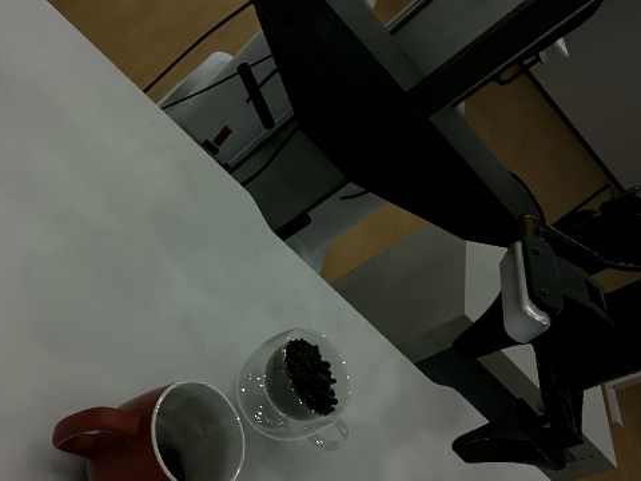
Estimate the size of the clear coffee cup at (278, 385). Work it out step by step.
Actual span ≈ 10.8 cm
Endpoints: (236, 383), (351, 391)
Span in pixels = sqrt((351 - 236)^2 + (391 - 383)^2) = 115 px
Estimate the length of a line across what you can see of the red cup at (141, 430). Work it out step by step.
Actual span ≈ 13.3 cm
Endpoints: (53, 430), (242, 430)
Span in pixels = 242 - 53 = 189 px
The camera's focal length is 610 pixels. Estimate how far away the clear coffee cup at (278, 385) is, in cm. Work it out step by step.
Distance from the camera = focal length * actual span / span in pixels = 610 * 10.8 / 115 = 57.3 cm
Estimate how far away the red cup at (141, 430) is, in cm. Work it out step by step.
Distance from the camera = focal length * actual span / span in pixels = 610 * 13.3 / 189 = 42.9 cm
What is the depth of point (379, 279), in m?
1.71
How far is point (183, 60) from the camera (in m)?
2.19
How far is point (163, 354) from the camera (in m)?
0.55
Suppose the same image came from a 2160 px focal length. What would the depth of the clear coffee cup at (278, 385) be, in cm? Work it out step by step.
Distance from the camera = focal length * actual span / span in pixels = 2160 * 10.8 / 115 = 202.9 cm
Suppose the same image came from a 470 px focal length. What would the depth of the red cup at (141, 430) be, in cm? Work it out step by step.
Distance from the camera = focal length * actual span / span in pixels = 470 * 13.3 / 189 = 33.1 cm
